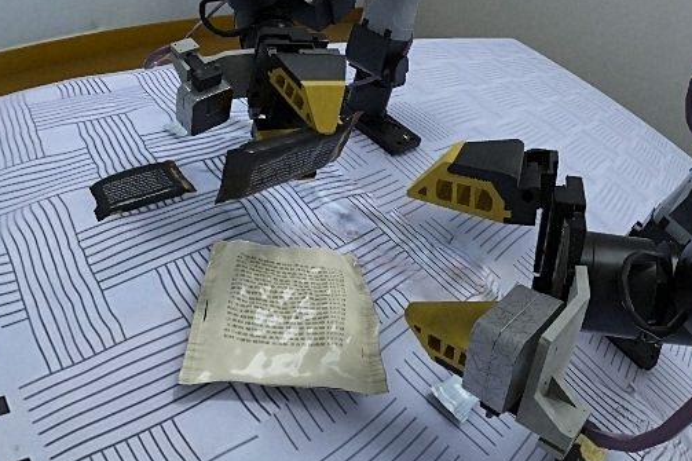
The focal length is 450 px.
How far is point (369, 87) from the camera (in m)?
0.647
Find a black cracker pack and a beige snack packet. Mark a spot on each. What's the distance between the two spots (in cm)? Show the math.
Black cracker pack: pixel (297, 156), depth ≈ 32.4 cm
Beige snack packet: pixel (275, 321), depth ≈ 34.5 cm
Difference across the image ≈ 13.0 cm
Depth difference = 34.5 - 32.4 = 2.1 cm
Total distance = sqrt(difference across the image^2 + depth difference^2) = sqrt(13.0^2 + 2.1^2) = 13.2 cm
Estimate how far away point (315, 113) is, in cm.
31.6
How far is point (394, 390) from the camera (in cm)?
35.7
